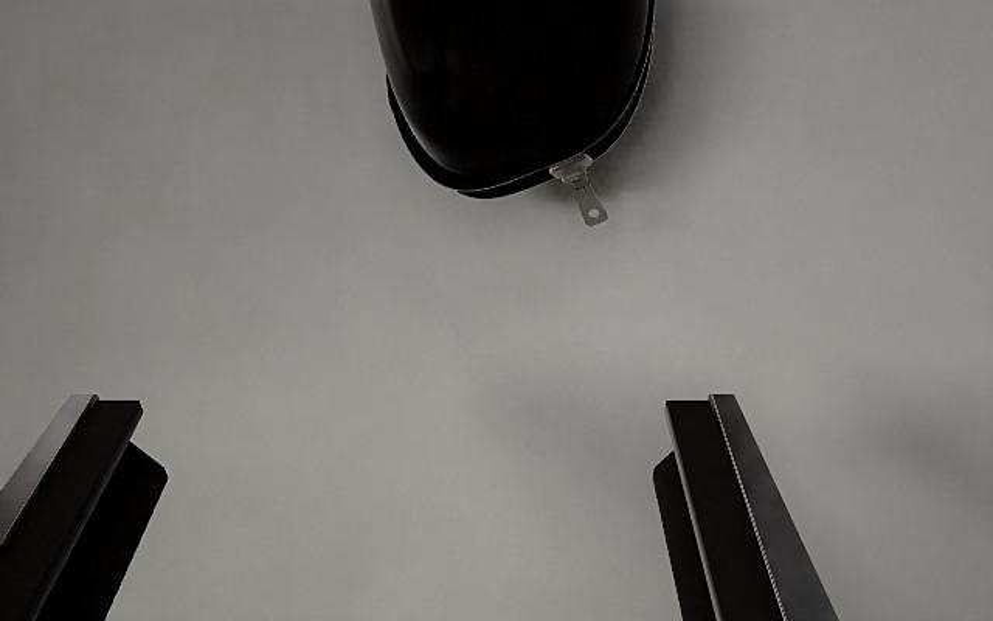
(1) Should the end effector go left or right so it's aligned with the point at x=903, y=123?
Solution: right
(2) Would the hand remain short of the point at x=903, y=123 following a 12 centimetres forward move along its axis?
Solution: no
(3) Tell me the distance between the camera and the point at x=765, y=325. Roughly is fine. Don't use digits.
Solution: nineteen centimetres
(4) Where does the point at x=148, y=152 sit, left or right, with respect to the gripper?
Solution: left
(5) How far into the scene is the point at x=148, y=152, counting from the camera? Roughly is fine. Don't use digits.
Solution: twenty-seven centimetres
(6) Is the point at x=765, y=325 leftward or rightward of the gripper?
Solution: right
